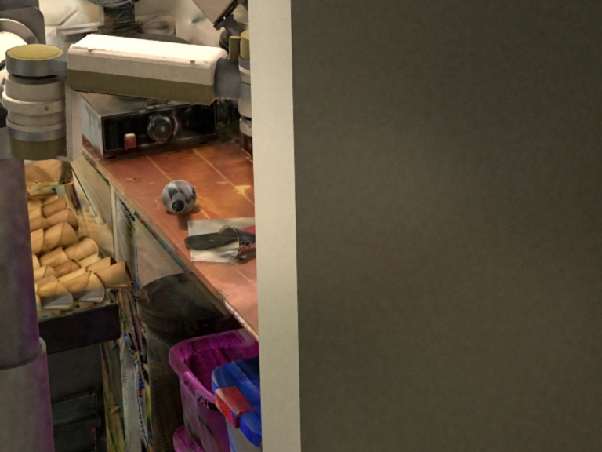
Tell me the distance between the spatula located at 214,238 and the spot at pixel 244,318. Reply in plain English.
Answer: 0.33 m or so.
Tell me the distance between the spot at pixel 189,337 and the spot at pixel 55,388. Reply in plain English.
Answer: 0.37 m or so.
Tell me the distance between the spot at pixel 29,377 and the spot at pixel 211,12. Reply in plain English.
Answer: 0.86 m or so.
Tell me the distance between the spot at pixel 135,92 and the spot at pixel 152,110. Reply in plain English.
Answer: 1.25 m or so.
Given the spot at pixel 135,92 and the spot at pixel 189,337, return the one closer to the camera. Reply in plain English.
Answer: Going with the spot at pixel 135,92.
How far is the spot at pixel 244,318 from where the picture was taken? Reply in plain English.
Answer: Looks like 3.23 m.
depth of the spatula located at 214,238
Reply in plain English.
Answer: 3.52 m from the camera.
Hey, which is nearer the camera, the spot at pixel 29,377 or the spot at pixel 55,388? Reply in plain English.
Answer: The spot at pixel 29,377 sits closer.
